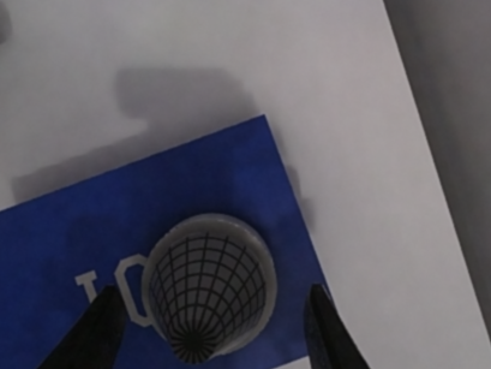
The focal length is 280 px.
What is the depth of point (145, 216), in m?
0.137
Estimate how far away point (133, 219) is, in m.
0.137
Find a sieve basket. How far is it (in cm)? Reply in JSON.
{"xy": [222, 261], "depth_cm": 10.8}
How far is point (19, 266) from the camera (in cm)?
13.6
